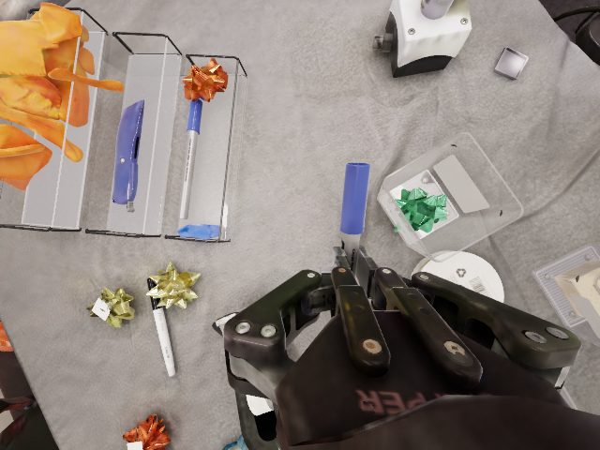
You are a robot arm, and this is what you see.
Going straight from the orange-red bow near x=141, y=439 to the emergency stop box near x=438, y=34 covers 61.4 cm.
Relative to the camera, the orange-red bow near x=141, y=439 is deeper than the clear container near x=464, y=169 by 3.9 cm.
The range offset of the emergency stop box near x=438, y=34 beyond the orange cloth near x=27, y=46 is 4.7 cm.
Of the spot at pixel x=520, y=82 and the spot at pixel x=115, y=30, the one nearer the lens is the spot at pixel x=520, y=82.
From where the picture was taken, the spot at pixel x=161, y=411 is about 30.9 cm away.
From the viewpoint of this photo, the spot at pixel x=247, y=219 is 31.3 cm away.
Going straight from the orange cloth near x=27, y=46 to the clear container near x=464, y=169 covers 44.7 cm.
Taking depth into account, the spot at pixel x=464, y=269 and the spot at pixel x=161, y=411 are 45.3 cm apart.
